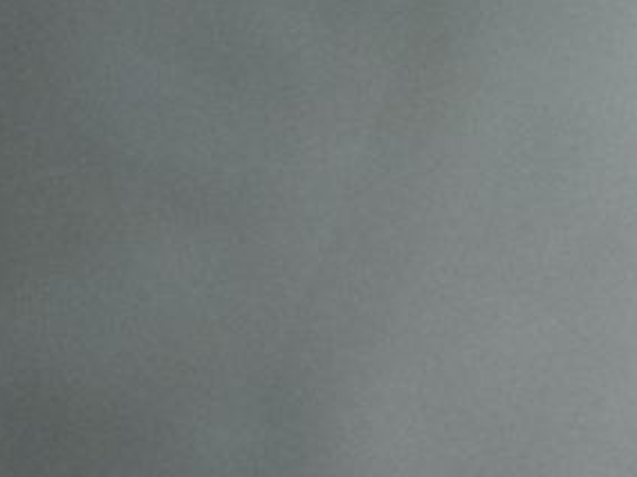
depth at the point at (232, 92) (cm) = 67.0
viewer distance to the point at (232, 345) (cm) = 67.1
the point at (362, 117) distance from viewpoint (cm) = 72.4
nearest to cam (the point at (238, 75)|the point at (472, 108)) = point at (238, 75)
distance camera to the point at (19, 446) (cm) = 60.0
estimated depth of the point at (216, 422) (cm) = 66.5
